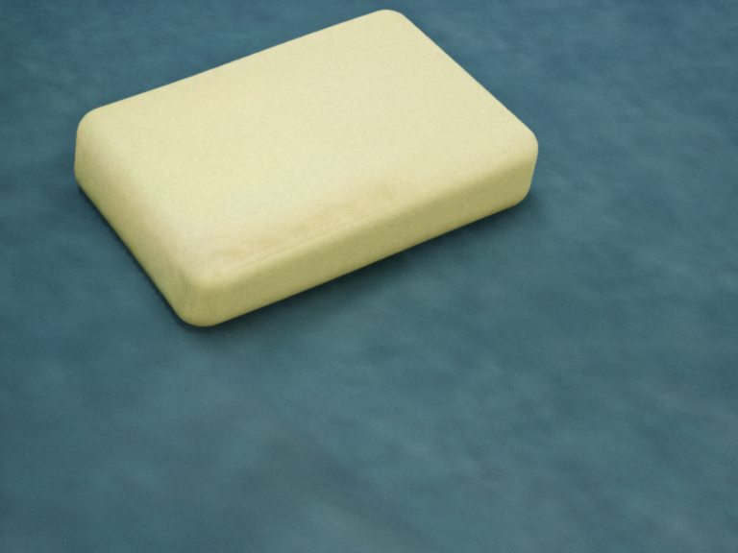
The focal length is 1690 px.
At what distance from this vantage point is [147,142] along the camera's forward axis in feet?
1.366

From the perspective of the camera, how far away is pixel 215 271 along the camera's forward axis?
0.382 meters

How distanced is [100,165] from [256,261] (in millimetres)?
56

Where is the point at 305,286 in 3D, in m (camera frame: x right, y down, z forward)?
(-0.015, 0.002, 0.403)

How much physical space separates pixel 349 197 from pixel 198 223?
0.036 metres

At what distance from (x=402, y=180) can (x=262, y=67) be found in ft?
0.193

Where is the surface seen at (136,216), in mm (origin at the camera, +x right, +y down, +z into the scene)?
(-56, -14, 405)

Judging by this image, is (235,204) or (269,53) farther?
(269,53)

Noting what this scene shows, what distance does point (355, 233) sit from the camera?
1.305ft

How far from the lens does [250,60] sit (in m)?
0.441

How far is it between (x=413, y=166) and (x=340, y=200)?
0.021 metres

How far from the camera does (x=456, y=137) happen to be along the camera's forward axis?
41.7cm

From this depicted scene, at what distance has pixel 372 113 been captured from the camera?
42.5 cm

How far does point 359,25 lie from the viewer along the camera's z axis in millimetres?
454

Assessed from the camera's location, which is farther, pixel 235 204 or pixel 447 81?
pixel 447 81

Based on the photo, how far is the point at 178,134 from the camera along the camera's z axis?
42.0 cm
